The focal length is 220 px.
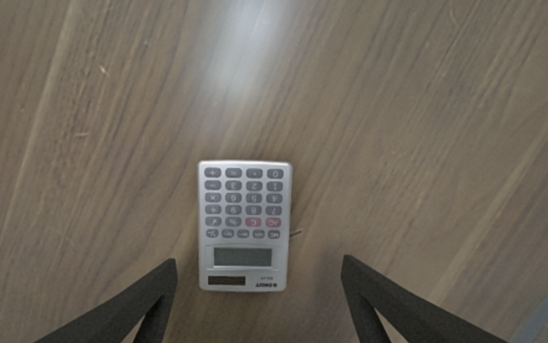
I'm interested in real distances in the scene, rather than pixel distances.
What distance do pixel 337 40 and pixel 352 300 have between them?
132 millimetres

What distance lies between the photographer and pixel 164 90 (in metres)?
0.122

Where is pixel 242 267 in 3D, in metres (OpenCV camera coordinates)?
(-0.023, 0.061, 0.143)

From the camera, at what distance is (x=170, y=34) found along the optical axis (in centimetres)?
11.6

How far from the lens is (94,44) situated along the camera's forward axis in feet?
0.369

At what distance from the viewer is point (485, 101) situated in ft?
0.474

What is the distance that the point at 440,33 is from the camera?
0.133 metres

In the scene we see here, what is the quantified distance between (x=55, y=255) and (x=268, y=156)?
0.513 ft

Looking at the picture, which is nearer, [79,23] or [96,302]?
[79,23]

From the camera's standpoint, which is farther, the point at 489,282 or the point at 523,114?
the point at 489,282

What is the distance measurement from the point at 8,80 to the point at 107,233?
10.6 cm

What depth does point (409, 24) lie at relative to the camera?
0.130 metres

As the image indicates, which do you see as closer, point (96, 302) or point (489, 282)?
point (96, 302)

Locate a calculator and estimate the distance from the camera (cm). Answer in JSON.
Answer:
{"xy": [251, 225], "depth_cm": 13.6}

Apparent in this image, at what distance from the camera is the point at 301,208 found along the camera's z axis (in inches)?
5.79

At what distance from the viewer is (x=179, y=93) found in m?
0.123

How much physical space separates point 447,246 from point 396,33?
0.459 feet

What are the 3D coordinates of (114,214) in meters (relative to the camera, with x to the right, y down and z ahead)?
(-0.105, 0.027, 0.134)
